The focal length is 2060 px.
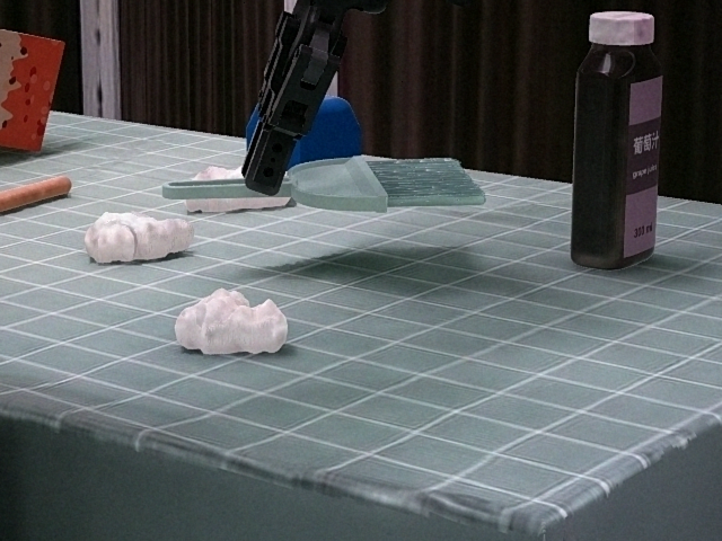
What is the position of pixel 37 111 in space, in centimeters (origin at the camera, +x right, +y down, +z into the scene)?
(-26.0, -12.8, 165.4)

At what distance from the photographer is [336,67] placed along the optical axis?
47.47 inches

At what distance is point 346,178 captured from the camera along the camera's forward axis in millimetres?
1301

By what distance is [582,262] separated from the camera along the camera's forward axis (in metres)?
1.305

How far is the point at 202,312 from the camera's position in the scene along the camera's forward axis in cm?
112.3

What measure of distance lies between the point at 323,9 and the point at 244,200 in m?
0.267

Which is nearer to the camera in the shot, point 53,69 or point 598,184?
point 598,184

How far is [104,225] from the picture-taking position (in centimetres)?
131.6

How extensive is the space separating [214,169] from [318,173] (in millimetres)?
165

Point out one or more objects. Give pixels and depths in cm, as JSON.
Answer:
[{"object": "crumpled tissue", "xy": [218, 317], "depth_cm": 112.2}, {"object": "dark bottle", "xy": [615, 142], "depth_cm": 128.1}, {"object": "green hand brush", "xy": [387, 180], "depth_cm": 128.6}, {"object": "wooden stick", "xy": [44, 186], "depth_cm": 148.6}]

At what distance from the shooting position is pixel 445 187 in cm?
125.8

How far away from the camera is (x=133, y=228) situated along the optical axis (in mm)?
1318

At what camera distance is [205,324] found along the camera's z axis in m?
1.118

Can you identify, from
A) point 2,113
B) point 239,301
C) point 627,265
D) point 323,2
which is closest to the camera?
point 239,301

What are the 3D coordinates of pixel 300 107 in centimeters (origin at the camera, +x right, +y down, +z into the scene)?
(-3.8, -10.2, 128.7)

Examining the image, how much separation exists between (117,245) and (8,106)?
0.355 meters

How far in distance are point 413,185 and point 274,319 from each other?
0.187m

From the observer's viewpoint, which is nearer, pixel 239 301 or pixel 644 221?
pixel 239 301
